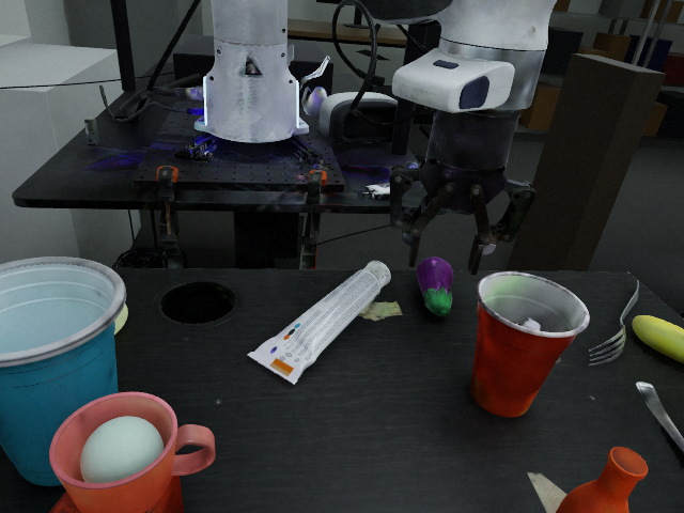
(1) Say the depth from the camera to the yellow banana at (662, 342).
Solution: Approximately 47.2 cm.
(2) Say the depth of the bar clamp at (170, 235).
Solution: Approximately 66.2 cm.
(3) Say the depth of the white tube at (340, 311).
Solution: Approximately 45.6 cm.
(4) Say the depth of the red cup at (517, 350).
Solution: Approximately 34.8 cm.
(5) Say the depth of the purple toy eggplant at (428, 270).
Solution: Approximately 51.9 cm.
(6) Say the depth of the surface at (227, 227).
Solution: Approximately 222.9 cm.
